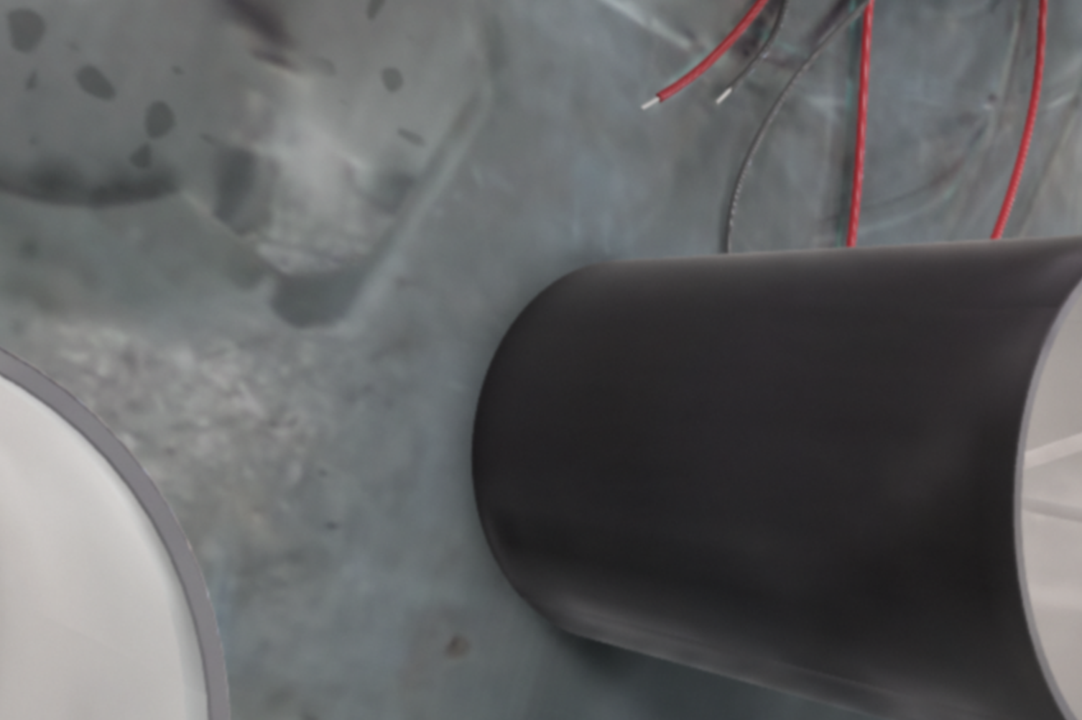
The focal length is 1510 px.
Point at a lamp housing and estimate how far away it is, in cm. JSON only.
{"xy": [865, 502], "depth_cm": 28.2}
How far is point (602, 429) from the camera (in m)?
0.349
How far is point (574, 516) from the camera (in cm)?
35.6
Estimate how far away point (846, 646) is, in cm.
29.5
